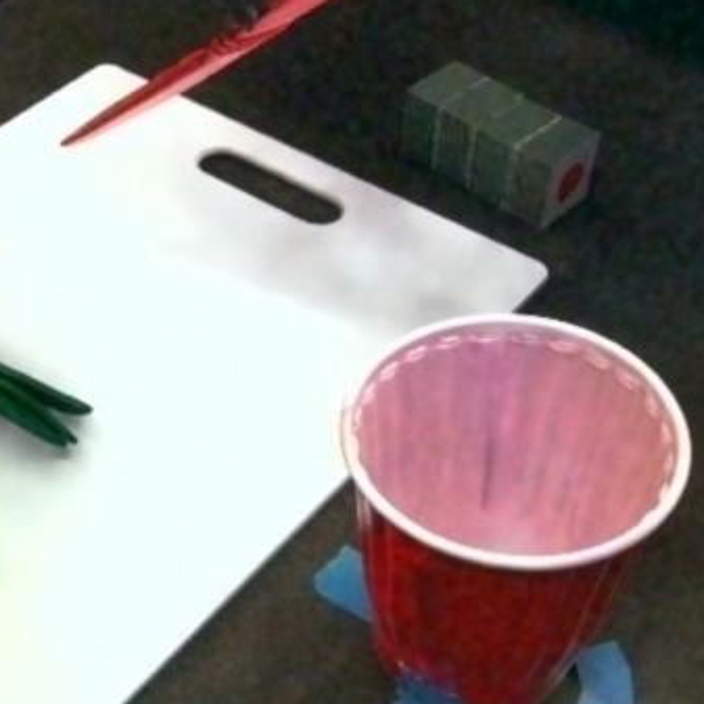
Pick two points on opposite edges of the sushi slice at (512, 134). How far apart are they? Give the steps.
Real span: about 5.0 cm
Endpoints: (474, 193), (533, 102)
Span in pixels = sqrt((533 - 474)^2 + (193 - 102)^2) = 108 px
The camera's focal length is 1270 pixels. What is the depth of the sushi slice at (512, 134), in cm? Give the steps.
Distance from the camera = focal length * real span / span in pixels = 1270 * 5.0 / 108 = 58.8 cm
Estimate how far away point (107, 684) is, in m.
0.426
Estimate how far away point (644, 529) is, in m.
0.333
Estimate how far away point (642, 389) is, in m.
0.377
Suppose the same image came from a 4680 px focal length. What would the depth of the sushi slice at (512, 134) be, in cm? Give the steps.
Distance from the camera = focal length * real span / span in pixels = 4680 * 5.0 / 108 = 216.7 cm
